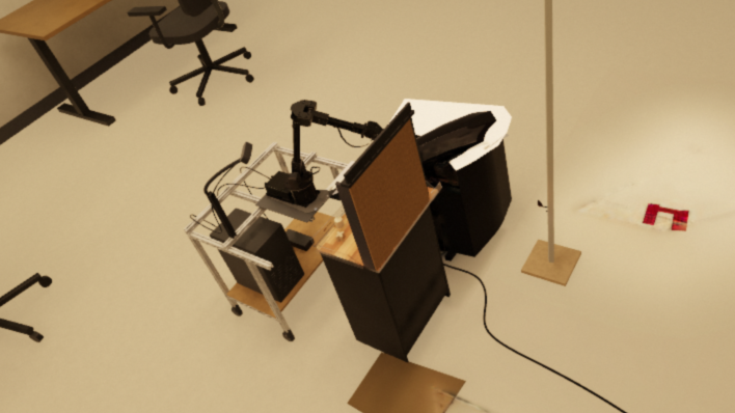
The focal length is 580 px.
> Which one is closer up, the spot at (x=234, y=271) or the spot at (x=366, y=193)?
spot at (x=366, y=193)
> Please tell me the depth of the spot at (x=534, y=275) as seen from the camera. (in meters) Leave out the unit.
2.33
> Could you estimate how far the spot at (x=424, y=155) is from the camera in meters? Leave out the unit.
2.18
